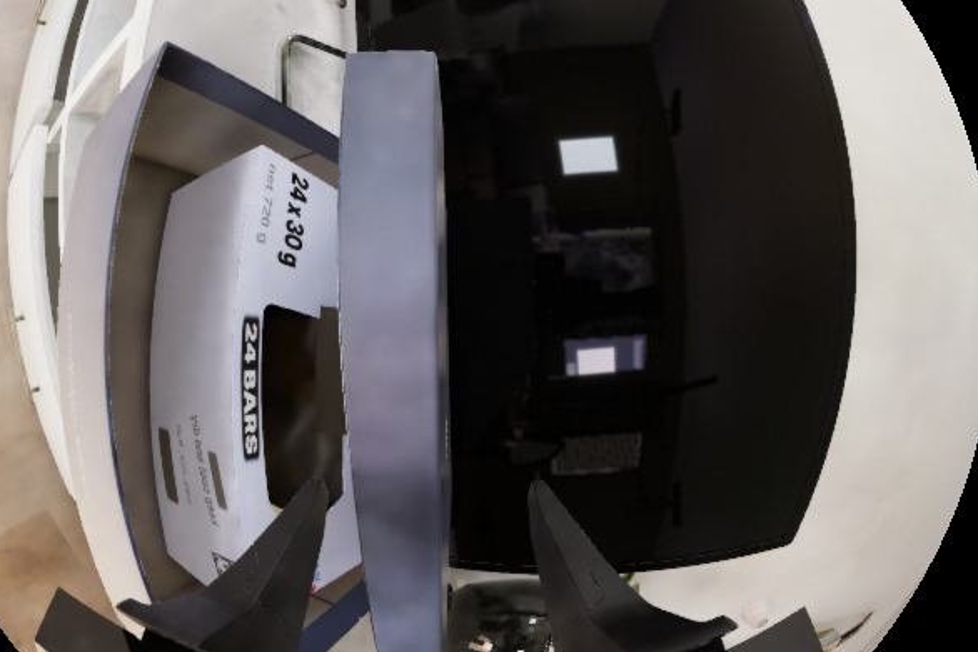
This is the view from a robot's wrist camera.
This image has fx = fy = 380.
In this picture, point <666, 79> is left of the gripper or right?
a. right
b. left
a
What's the z-distance of point <666, 79> from the camera?
a. 6.8 inches
b. 11.4 inches
b
fingers to point <771, 215> how far
a. 35.3 inches
b. 16.3 inches
c. 24.0 inches
d. 52.0 inches
b
On which side, left or right, of the fingers is point <341, 581>?
a. right
b. left
b
How far is point <341, 581> in front of your fingers, counting only the direction they point?
a. 1.2 inches
b. 0.6 inches
c. 0.3 inches
d. 2.2 inches
a
